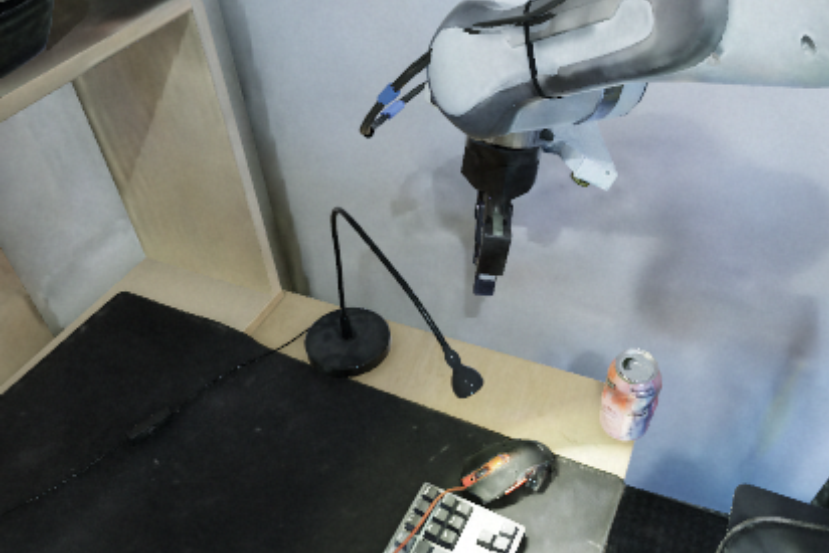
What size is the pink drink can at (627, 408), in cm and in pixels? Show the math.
Real size ≈ 12.4 cm
Edges: (619, 440), (642, 350)
Size in pixels = √((642 - 619)² + (440 - 350)²) = 93 px
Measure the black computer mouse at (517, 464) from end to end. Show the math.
Real size ≈ 11.6 cm
Edges: (461, 480), (552, 455)
Size in pixels = √((552 - 461)² + (480 - 455)²) = 94 px
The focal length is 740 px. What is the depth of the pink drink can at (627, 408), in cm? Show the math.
Depth = focal length · real size / size in pixels = 740 · 12.4 / 93 = 98.7 cm
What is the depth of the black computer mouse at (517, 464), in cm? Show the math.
Depth = focal length · real size / size in pixels = 740 · 11.6 / 94 = 91.3 cm
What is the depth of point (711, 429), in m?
1.568
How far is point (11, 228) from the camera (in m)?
0.996
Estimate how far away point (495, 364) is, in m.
1.062
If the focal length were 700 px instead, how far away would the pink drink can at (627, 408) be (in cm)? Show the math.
Depth = focal length · real size / size in pixels = 700 · 12.4 / 93 = 93.3 cm
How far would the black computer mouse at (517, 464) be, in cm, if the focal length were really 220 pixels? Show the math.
Depth = focal length · real size / size in pixels = 220 · 11.6 / 94 = 27.1 cm
